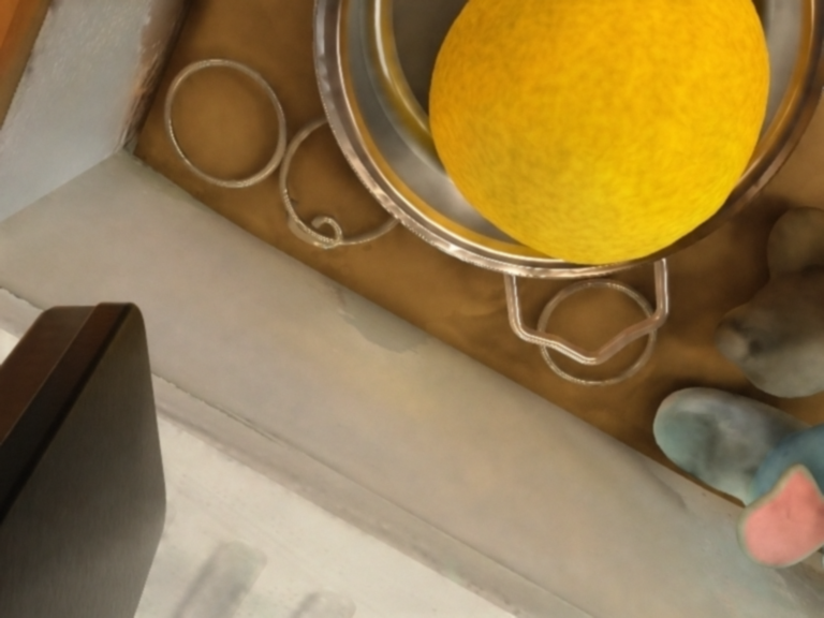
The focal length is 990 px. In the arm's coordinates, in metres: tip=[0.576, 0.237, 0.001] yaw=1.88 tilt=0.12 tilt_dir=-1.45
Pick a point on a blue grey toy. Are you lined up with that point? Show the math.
Blue grey toy: pixel (779, 491)
Going straight down, the gripper lands at: (552, 123)
Gap right in the image ≈ 0.053 m
Gap up in the image ≈ -0.083 m
Image right, in the arm's axes = (cos(yaw), sin(yaw)) = (cos(1.88), sin(1.88)) = (-0.304, 0.953)
Image up, in the arm's axes = (-sin(yaw), cos(yaw)) = (-0.953, -0.304)
Move = gap right × image right + gap up × image up = 0.053 × (-0.304, 0.953) + (-0.083) × (-0.953, -0.304) = (0.063, 0.076) m
Goal = tip + move = (0.576, 0.237) + (0.063, 0.076) = (0.639, 0.313) m
Distance to move = √(0.063² + 0.076²) = 0.099 m
Lined up (within 0.02 m)? 0.099 ≥ 0.02, so no
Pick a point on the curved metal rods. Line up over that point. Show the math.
Curved metal rods: pixel (543, 349)
Going straight down, the gripper lands at: (552, 123)
Gap right in the image ≈ 0.003 m
Gap up in the image ≈ -0.074 m
Image right, in the arm's axes = (cos(yaw), sin(yaw)) = (cos(1.88), sin(1.88)) = (-0.304, 0.953)
Image up, in the arm's axes = (-sin(yaw), cos(yaw)) = (-0.953, -0.304)
Move = gap right × image right + gap up × image up = 0.003 × (-0.304, 0.953) + (-0.074) × (-0.953, -0.304) = (0.070, 0.025) m
Goal = tip + move = (0.576, 0.237) + (0.070, 0.025) = (0.646, 0.262) m
Distance to move = √(0.070² + 0.025²) = 0.074 m
Already lined up (within 0.02 m)? 0.074 ≥ 0.02, so no
